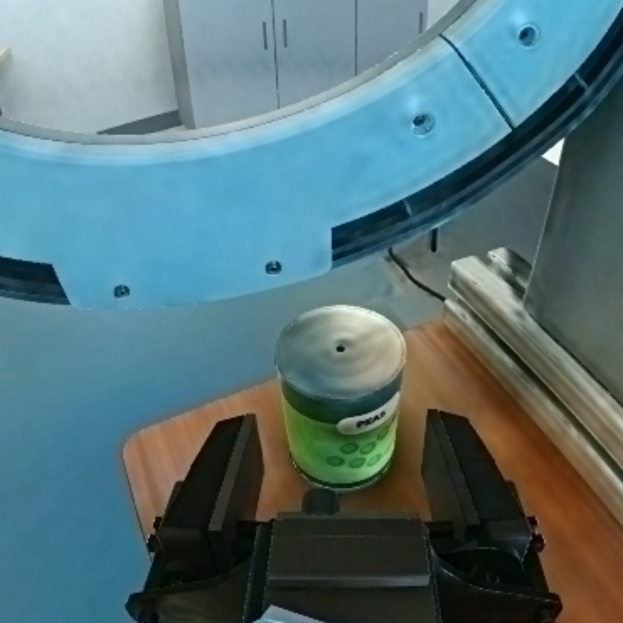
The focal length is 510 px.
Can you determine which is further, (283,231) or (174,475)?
(174,475)

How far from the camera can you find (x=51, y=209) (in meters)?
0.10

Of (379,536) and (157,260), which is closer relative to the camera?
(379,536)

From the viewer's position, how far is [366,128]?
102 mm

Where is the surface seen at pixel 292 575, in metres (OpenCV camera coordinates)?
(-0.003, 0.035, 0.061)

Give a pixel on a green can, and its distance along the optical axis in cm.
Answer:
(347, 401), 14.9 cm

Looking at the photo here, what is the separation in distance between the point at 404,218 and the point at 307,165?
0.107 ft

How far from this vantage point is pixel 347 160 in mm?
107

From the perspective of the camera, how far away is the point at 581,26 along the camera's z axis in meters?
0.09

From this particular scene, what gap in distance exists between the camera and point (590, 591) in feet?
0.47

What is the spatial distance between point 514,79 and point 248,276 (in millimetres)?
77

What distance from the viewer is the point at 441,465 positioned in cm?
12.7

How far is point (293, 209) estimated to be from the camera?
4.43 inches

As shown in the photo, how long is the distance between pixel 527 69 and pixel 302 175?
0.182 feet

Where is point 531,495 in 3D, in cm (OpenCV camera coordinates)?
(8.7, 7.1, 17.8)

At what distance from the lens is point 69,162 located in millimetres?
93

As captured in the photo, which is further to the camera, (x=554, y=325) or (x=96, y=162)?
(x=554, y=325)
